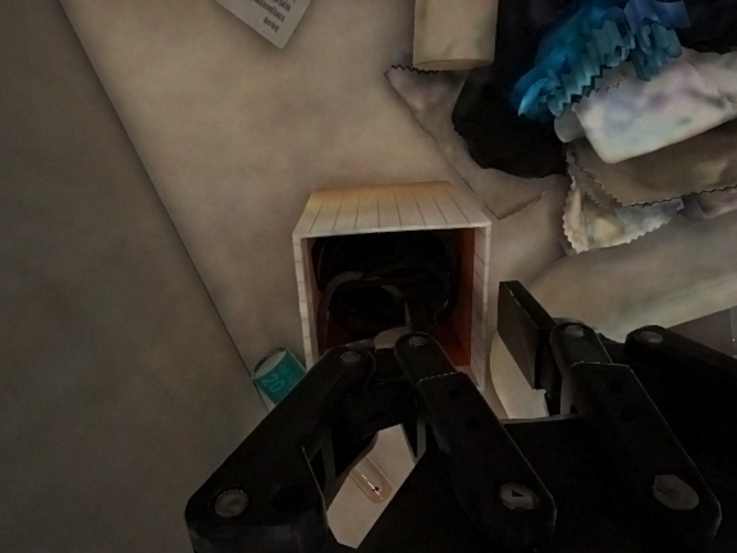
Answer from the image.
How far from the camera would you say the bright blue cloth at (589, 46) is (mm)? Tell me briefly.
I'd estimate 147 mm.
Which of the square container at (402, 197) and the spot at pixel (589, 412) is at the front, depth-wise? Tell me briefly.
The spot at pixel (589, 412) is nearer.
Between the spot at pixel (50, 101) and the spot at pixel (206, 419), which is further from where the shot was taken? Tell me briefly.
The spot at pixel (206, 419), I'd say.
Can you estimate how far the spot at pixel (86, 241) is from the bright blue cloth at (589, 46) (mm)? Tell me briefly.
179 mm or so.
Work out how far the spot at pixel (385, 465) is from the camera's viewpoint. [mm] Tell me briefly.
282 mm, roughly.
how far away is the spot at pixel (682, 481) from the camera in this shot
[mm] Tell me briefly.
73 mm.
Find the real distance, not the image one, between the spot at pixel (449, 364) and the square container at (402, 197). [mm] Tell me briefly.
approx 91 mm
